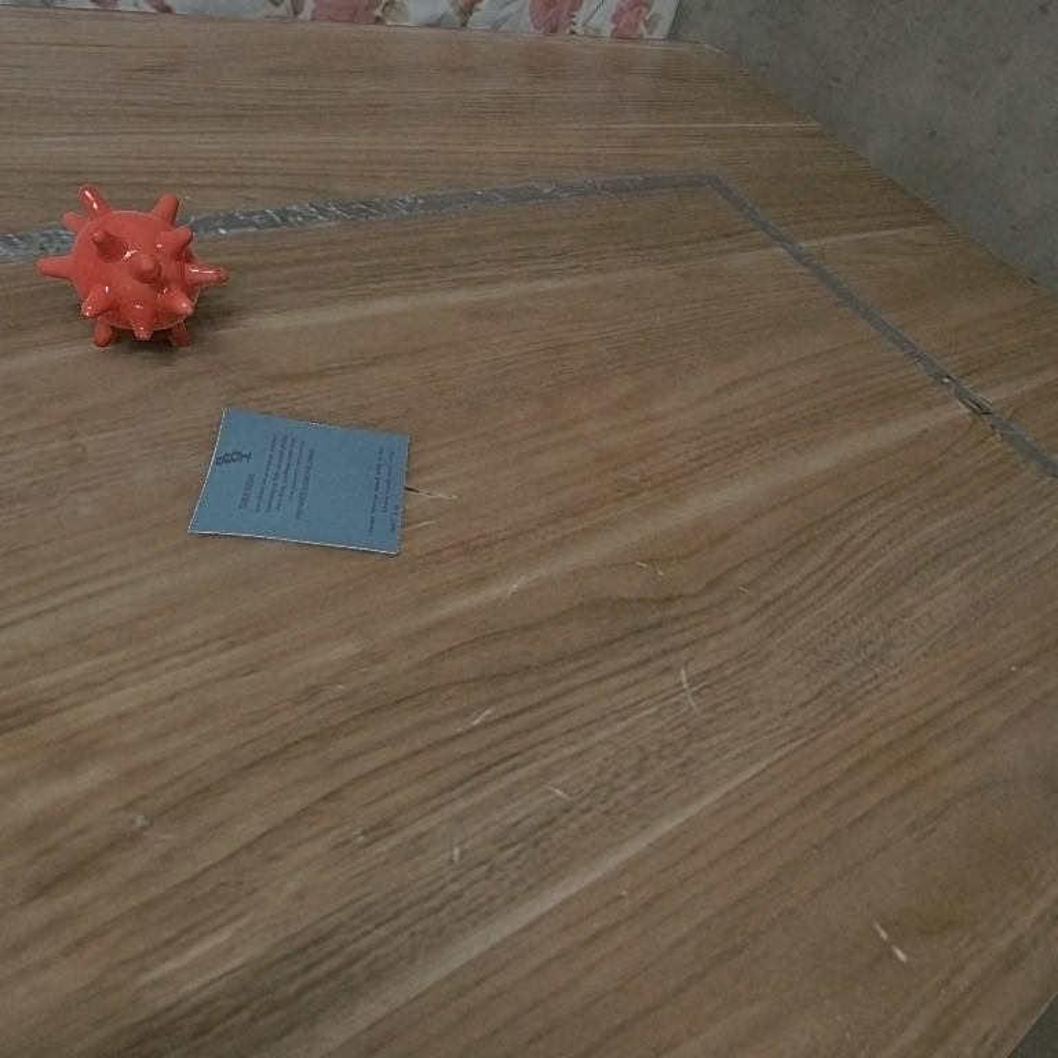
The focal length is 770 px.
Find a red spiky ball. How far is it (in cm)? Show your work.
Position in the image: (138, 296)
Edge pixels: (93, 336), (175, 197)
Span in pixels = √((175 − 93)² + (336 − 197)²) = 161 px
Physical span ≈ 6.9 cm
Distance = focal length × physical span / span in pixels = 770 × 6.9 / 161 = 33.0 cm
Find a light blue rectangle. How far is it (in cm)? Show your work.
Position in the image: (316, 485)
Edge pixels: (209, 470), (403, 490)
Span in pixels = √((403 − 209)² + (490 − 470)²) = 195 px
Physical span ≈ 7.6 cm
Distance = focal length × physical span / span in pixels = 770 × 7.6 / 195 = 30.0 cm
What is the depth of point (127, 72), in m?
0.486
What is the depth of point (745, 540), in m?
0.360
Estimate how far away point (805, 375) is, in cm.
46.4
